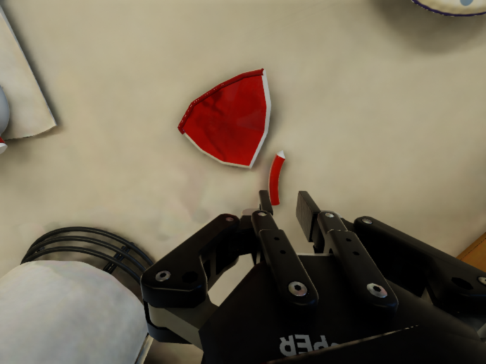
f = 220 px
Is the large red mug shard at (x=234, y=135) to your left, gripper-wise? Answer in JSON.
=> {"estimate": true}
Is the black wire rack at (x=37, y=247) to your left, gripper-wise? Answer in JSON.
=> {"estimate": true}
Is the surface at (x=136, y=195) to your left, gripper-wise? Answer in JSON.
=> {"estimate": true}
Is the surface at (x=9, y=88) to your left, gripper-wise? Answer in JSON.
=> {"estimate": true}
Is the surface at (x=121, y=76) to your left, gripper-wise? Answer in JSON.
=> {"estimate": true}
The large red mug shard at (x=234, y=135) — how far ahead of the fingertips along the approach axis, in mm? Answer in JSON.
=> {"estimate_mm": 51}
